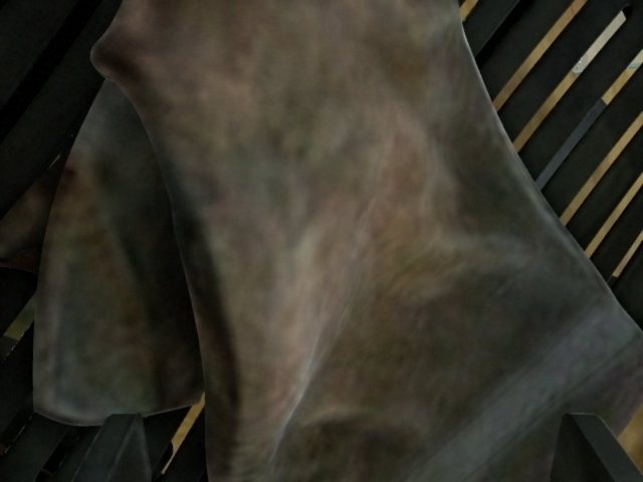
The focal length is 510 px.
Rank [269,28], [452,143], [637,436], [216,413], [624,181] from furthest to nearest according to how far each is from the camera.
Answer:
[637,436], [624,181], [452,143], [216,413], [269,28]

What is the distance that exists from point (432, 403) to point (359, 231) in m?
0.146

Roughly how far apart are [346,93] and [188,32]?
5.0 cm

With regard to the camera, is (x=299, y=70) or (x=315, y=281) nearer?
(x=299, y=70)

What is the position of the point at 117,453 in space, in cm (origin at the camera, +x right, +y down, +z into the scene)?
(-3.7, 3.8, 9.2)

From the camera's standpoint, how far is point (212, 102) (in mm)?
136

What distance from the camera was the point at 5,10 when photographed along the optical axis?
0.688 feet

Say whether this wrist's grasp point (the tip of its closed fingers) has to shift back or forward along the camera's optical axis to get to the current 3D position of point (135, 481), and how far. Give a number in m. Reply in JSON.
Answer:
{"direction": "back", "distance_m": 0.019}

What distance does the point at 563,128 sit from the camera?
0.969ft

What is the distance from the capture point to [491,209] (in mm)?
279

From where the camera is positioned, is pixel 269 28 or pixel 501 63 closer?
pixel 269 28

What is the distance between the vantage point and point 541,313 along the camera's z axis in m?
0.302

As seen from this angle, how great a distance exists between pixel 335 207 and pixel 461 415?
19.3cm

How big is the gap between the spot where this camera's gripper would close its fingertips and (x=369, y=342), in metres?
0.141

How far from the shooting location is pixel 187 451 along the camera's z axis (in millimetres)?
262

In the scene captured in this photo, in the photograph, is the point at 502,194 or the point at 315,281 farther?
the point at 502,194

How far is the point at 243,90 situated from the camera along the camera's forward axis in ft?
0.450

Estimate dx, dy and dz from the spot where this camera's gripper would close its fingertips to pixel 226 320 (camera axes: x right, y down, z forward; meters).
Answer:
(-0.036, -0.015, 0.036)

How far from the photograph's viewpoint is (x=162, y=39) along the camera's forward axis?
0.138m

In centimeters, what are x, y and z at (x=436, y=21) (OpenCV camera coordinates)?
(4.7, -8.9, 20.7)

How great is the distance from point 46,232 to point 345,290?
122 millimetres

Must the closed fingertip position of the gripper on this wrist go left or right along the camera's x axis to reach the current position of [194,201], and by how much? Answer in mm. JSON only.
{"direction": "left", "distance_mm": 42}

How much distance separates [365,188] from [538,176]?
16.7cm

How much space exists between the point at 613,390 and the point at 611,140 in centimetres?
15.1

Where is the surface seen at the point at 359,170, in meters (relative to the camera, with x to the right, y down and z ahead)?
(0.013, -0.023, 0.169)

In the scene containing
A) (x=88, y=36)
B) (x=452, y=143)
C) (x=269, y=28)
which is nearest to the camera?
(x=269, y=28)

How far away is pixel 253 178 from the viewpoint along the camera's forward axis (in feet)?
0.459
